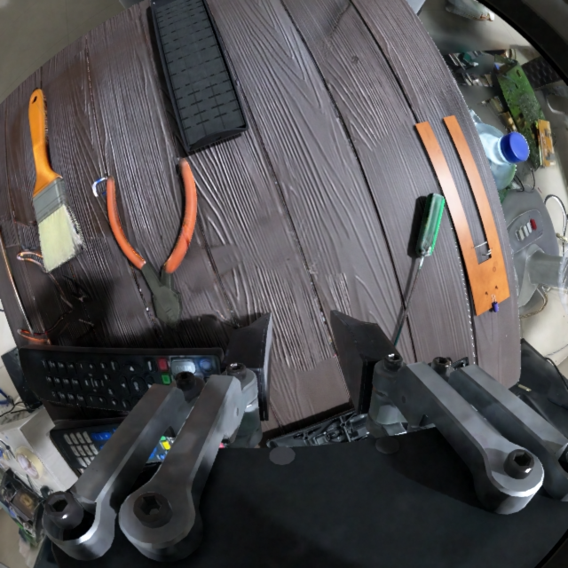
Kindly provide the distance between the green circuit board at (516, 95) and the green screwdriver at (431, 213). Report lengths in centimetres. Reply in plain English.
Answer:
The estimated distance from the green screwdriver at (431, 213) to the green circuit board at (516, 95) is 64 centimeters.
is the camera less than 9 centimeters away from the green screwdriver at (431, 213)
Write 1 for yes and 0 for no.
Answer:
0
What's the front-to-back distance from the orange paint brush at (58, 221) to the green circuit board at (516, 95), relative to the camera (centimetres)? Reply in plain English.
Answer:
The difference in camera distance, the green circuit board at (516, 95) minus the orange paint brush at (58, 221), is 25 centimeters.
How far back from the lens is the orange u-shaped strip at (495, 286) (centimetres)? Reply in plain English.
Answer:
The camera is separated from the orange u-shaped strip at (495, 286) by 19 centimeters.
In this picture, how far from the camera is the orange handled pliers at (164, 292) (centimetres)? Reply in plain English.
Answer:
The z-distance from the camera to the orange handled pliers at (164, 292) is 18 centimeters.
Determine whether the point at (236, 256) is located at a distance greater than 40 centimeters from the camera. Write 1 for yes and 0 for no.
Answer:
0
